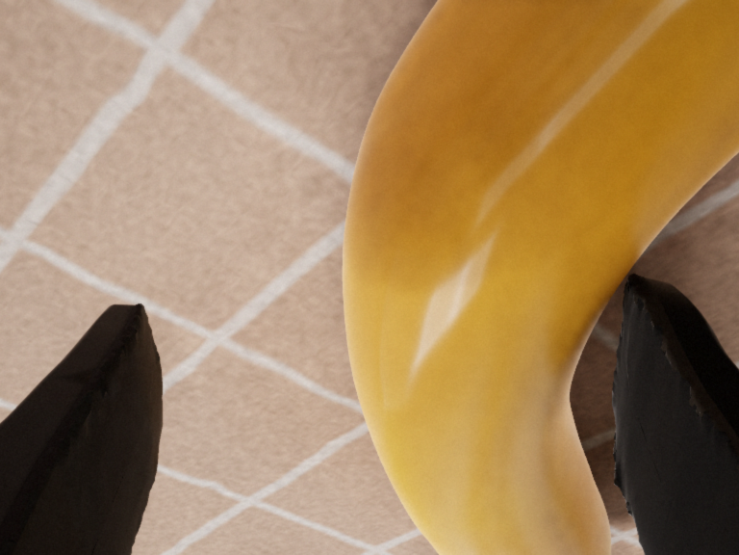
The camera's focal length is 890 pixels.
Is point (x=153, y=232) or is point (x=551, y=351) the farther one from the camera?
Point (x=153, y=232)

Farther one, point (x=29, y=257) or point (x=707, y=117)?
Point (x=29, y=257)

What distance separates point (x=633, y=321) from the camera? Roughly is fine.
11 cm

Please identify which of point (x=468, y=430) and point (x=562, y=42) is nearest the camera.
Point (x=562, y=42)

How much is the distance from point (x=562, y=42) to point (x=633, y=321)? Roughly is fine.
4 cm

